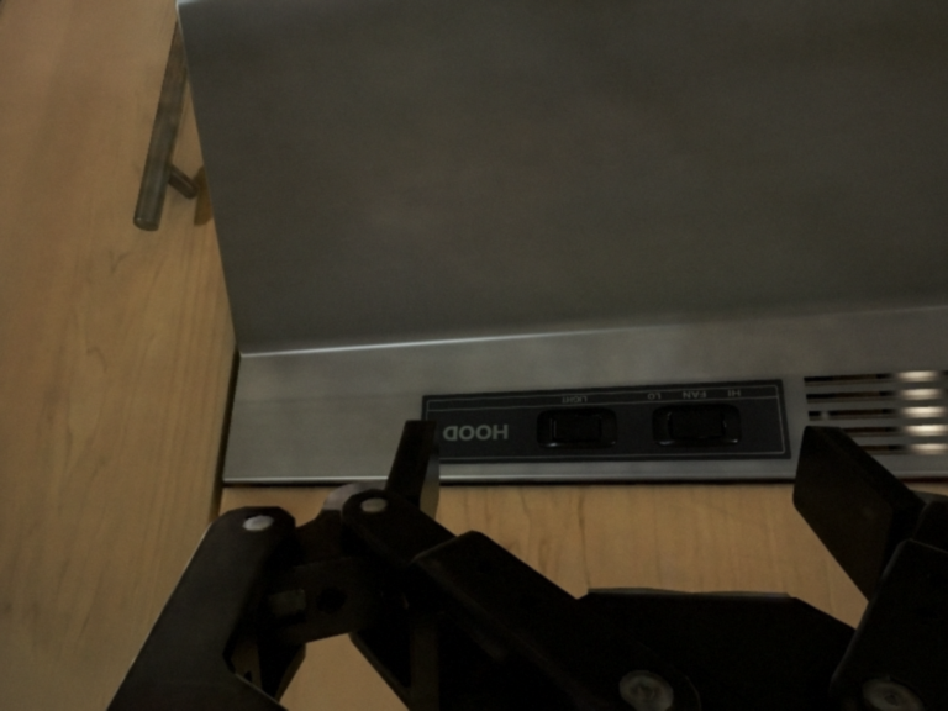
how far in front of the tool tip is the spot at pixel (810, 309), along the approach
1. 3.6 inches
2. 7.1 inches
1
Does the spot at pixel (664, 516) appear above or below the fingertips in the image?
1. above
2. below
2
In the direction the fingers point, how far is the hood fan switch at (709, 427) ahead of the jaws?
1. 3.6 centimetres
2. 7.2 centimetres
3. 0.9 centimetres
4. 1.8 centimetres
2
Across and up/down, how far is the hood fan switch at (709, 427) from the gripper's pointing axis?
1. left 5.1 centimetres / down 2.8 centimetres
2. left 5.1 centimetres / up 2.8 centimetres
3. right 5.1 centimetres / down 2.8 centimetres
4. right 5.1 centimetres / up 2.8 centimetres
3
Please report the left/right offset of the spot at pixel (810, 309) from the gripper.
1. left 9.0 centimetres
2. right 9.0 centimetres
2
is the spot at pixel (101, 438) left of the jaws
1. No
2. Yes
2
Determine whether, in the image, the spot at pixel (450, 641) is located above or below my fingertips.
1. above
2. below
2
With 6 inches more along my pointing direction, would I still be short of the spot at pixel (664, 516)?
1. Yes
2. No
2
